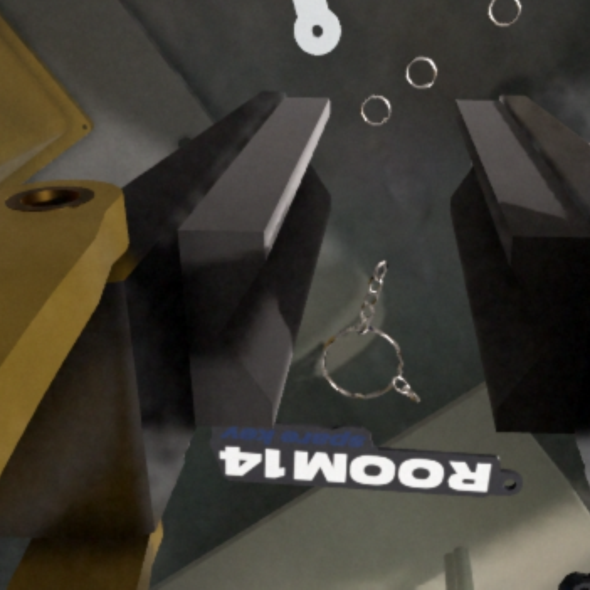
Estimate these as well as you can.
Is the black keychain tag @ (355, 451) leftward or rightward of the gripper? left
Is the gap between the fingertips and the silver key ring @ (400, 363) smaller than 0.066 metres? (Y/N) N.
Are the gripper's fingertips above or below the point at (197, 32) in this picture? Below.
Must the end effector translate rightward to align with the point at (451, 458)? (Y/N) Y.
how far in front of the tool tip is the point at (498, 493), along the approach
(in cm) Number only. 7.0
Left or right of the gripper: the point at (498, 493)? right
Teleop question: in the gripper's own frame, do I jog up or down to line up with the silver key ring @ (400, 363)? down
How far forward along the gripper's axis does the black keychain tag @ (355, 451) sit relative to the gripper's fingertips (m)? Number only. 0.069
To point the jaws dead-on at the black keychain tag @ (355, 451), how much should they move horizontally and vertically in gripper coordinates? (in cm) left 1.1, down 11.2
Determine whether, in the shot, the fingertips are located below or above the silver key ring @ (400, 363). Above.
